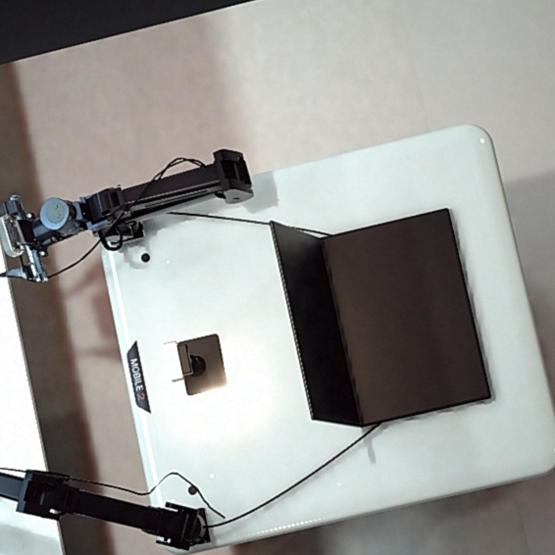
Query: So how much further back is point (327, 550) than the open laptop seen at (356, 335), then? Answer in m.
Result: 0.71
Query: Tell me the distance between the camera and point (122, 104). Answer in m.
Result: 5.57
Query: How far does point (235, 69) lie from the point of view of this shot? Answer in m.
Result: 5.54
Query: Point (79, 180) is how far from the camera? Answer in m.
Result: 5.55
Query: What distance is point (402, 23) from the camera at? Answer in m.
Result: 5.51
Query: Can you tell how far point (214, 374) is from the camera? Answer in m.
Result: 4.67
Query: How much distance separates the camera from point (326, 353)? Answer in m.
Result: 4.52
